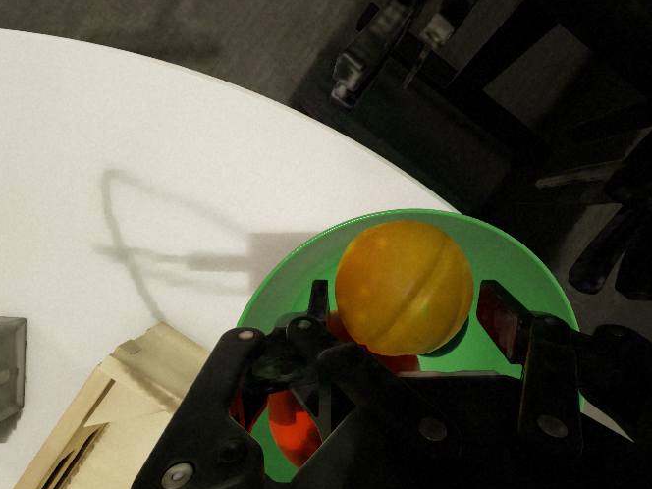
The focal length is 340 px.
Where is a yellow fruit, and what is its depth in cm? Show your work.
Location: (404, 284)
Edges: (334, 288), (474, 288)
Span in pixels = 474 − 334 = 140 px
Actual span ≈ 5.7 cm
Depth = focal length × actual span / span in pixels = 340 × 5.7 / 140 = 13.8 cm
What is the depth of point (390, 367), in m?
0.144
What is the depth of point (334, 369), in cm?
9.0
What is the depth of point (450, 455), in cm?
6.6
